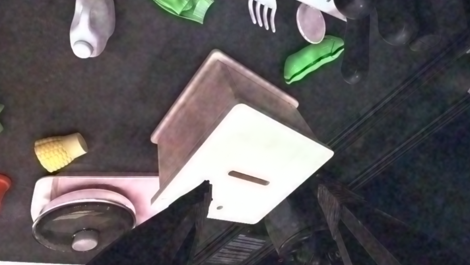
the pale yellow toy at (74, 146) lateral offset from jaws (centimeters; positive means right): -20.4
lateral gap from the gripper to the white bottle at (94, 24) (centimeters; positive means right): -12.8
EE-frame delta to the black pot lid (centimeters; use signs: + is right and up and forward): -23.4, -16.7, 10.9
gripper advance to level with the white bottle at (94, 24) (centimeters): 9.5
fingertip-to-toy knife at (353, 37) distance (centimeters): 11.5
